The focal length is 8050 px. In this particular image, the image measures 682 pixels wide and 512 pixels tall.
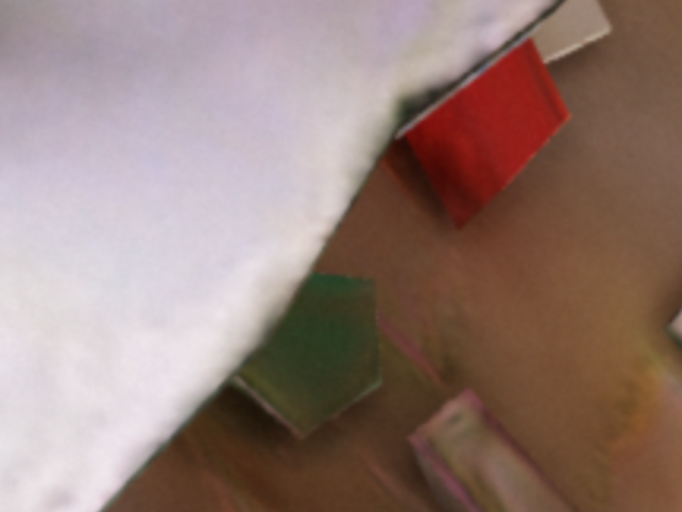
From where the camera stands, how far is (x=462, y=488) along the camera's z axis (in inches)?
74.18

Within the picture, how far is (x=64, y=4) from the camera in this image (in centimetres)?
150.5

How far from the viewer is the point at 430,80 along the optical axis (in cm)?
155.0

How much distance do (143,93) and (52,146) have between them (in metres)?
0.029

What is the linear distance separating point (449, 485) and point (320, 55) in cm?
36.2

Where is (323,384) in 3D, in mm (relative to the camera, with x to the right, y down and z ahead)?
(-4, 30, 1884)

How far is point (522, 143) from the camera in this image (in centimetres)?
194.9

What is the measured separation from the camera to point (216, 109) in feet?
4.961

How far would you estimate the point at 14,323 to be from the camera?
1452mm

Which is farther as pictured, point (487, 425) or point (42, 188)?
point (487, 425)

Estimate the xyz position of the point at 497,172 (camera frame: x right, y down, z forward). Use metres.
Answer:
(0.038, -0.020, 1.939)

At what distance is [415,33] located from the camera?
1.555 meters

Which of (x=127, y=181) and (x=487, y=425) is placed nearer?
(x=127, y=181)

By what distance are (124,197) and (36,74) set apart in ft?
0.094

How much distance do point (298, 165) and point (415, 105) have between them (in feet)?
0.122

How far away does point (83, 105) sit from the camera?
4.897ft

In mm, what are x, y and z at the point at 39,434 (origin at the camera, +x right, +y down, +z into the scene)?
(-54, 32, 1440)

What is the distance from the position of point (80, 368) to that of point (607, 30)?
58.1 centimetres

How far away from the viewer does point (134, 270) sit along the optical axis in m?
1.476

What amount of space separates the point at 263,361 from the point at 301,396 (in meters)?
0.014
